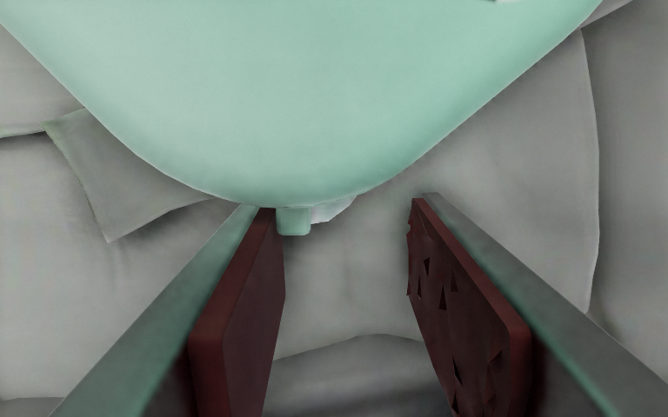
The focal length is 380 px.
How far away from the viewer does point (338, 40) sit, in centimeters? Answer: Approx. 4.0 cm
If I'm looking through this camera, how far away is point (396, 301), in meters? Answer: Approx. 0.087 m
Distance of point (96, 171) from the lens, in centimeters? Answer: Approx. 7.0 cm
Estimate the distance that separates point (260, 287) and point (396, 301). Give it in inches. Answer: Approx. 1.7 in
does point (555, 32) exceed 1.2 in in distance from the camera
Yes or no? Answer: Yes
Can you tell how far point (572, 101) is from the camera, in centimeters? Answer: Approx. 7.6 cm
